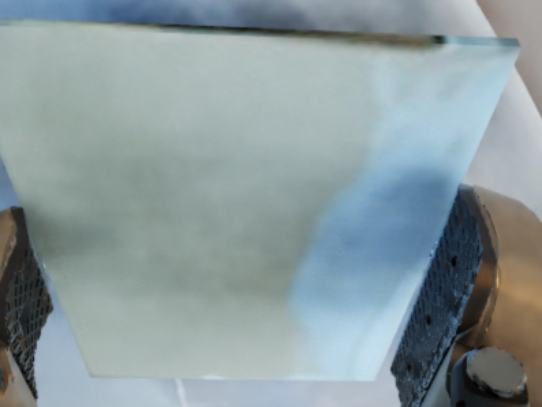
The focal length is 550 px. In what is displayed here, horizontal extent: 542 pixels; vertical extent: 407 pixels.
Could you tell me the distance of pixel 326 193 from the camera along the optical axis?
0.114 m

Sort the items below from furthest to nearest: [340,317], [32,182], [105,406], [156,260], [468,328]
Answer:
[105,406]
[340,317]
[156,260]
[32,182]
[468,328]

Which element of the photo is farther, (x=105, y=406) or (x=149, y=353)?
(x=105, y=406)

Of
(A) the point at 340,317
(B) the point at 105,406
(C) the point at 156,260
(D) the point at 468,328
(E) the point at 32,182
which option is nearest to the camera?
(D) the point at 468,328

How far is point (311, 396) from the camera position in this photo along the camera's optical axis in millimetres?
222

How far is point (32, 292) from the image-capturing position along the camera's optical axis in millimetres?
110

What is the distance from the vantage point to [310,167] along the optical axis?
0.356 ft

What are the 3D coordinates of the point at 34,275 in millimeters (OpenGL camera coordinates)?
(-48, -14, -110)

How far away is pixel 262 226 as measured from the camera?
0.122m

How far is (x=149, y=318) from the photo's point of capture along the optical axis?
0.150 metres

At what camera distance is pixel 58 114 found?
97 millimetres

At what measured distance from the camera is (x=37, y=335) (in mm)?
114

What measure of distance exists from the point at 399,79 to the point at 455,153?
0.072 feet

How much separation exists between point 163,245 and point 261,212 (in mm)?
25

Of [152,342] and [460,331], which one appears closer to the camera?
[460,331]

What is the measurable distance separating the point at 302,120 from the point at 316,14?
0.075ft

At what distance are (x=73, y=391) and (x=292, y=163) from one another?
177mm

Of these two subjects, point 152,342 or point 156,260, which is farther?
point 152,342

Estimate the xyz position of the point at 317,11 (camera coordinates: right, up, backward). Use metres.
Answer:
(0.009, 0.037, -0.107)

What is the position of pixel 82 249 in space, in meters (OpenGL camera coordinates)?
(-0.044, -0.011, -0.126)

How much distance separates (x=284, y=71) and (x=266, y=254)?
1.99 inches

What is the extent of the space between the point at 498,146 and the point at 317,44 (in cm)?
6.7

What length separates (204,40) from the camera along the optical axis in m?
0.087
